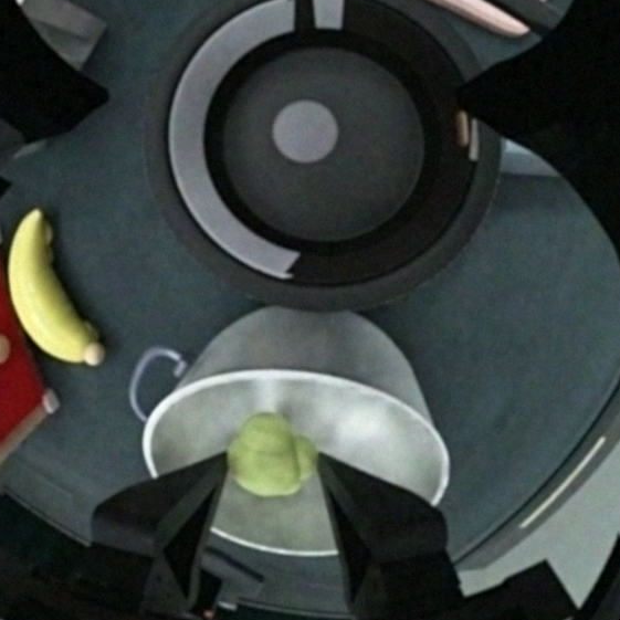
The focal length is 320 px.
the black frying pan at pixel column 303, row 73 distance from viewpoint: 4.0in
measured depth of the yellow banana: 5.5in
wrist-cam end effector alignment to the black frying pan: Right: 0.5in, up: 6.3in
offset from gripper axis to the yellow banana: Left: 4.7in, up: 2.4in
